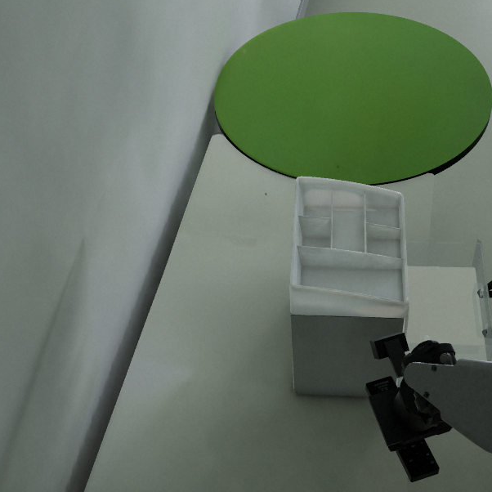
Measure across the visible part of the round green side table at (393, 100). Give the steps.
Actual span ≈ 59.4 cm
Endpoints: (215, 85), (491, 109)
Apparent span = √((491 - 215)² + (109 - 85)²) = 277 px
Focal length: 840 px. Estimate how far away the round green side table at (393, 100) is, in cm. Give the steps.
Depth = focal length · actual span / apparent span = 840 · 59.4 / 277 = 180.1 cm
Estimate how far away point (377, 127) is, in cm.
175.0
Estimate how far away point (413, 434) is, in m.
1.046
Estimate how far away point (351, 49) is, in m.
1.943
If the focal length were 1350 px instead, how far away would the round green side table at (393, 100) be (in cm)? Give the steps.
Depth = focal length · actual span / apparent span = 1350 · 59.4 / 277 = 289.5 cm
